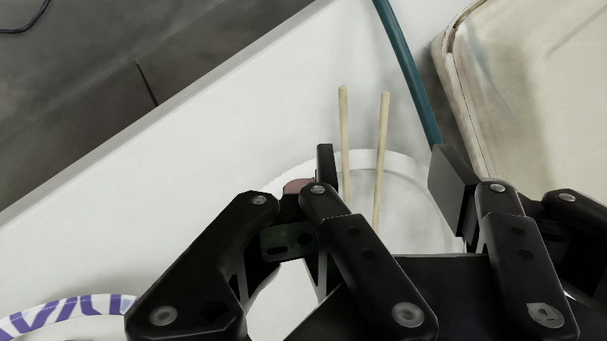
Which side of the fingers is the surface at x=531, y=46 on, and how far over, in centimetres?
9.2 centimetres to the right.
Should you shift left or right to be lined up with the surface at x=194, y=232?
Left.
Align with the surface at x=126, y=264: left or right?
Left.
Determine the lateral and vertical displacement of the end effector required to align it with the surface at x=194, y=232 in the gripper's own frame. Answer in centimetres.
The alignment correction needed for the surface at x=194, y=232 in the gripper frame is 10.3 centimetres to the left and 7.8 centimetres down.
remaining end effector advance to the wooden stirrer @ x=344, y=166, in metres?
About 0.073 metres.
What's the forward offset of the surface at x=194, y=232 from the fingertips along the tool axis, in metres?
I'd say 0.056 metres.
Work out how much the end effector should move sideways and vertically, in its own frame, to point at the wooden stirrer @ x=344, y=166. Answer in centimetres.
You'd move 0.6 centimetres to the left and 3.9 centimetres down.
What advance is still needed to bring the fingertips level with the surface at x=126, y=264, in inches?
The surface at x=126, y=264 is 1.5 inches ahead.
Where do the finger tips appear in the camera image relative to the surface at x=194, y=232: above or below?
In the camera image, the finger tips are above the surface at x=194, y=232.
